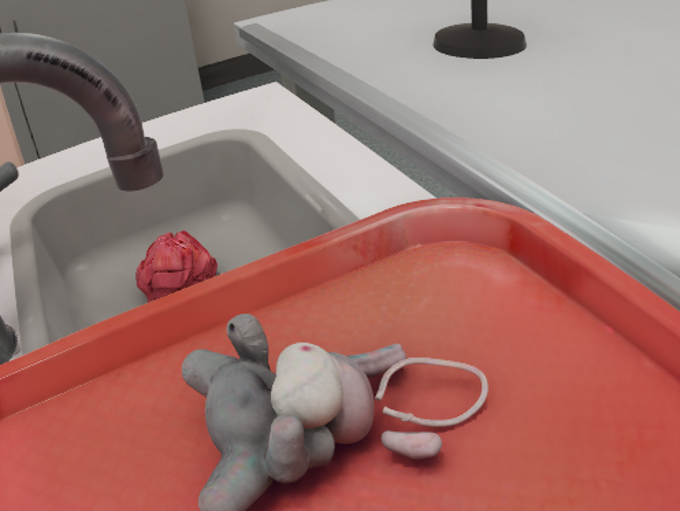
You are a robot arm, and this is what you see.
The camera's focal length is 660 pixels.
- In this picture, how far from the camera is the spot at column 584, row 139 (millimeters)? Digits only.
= 371
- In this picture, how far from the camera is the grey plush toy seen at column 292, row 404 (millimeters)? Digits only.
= 190
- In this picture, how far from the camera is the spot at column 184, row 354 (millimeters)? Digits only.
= 268
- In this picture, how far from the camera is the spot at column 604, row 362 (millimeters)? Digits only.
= 236
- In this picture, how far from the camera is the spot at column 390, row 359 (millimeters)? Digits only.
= 232
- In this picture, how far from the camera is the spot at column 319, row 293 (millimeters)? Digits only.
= 291
